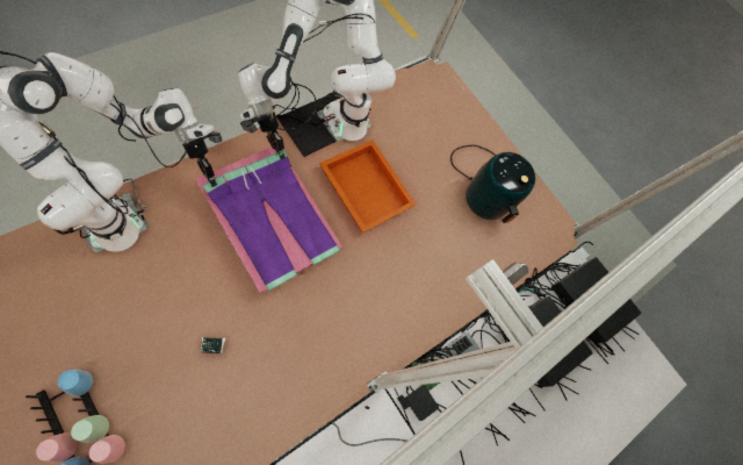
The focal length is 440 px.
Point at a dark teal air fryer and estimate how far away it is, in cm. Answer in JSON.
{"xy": [504, 183], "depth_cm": 177.4}
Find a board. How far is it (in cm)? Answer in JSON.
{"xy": [295, 255], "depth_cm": 169.3}
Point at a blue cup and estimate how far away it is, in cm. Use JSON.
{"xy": [69, 379], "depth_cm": 137.0}
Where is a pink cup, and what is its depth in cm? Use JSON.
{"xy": [114, 445], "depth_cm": 135.1}
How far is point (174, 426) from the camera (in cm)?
148.2
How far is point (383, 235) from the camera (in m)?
1.879
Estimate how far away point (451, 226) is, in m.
1.957
